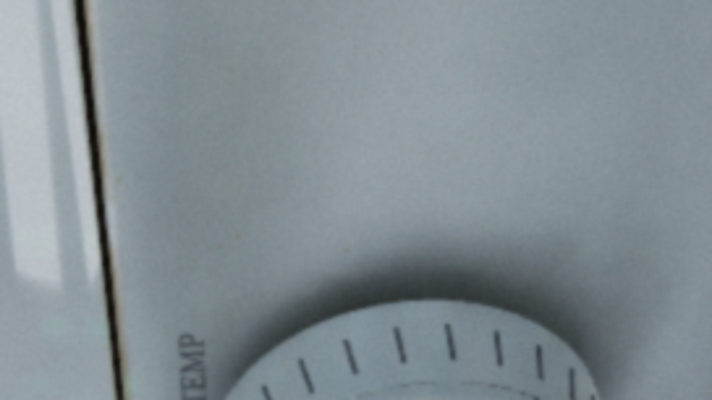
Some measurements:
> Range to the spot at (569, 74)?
About 127 millimeters.
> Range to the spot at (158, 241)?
About 132 millimeters.
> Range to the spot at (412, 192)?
About 134 millimeters.
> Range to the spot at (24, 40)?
About 112 millimeters.
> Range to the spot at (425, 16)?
About 119 millimeters.
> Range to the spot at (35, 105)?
About 117 millimeters.
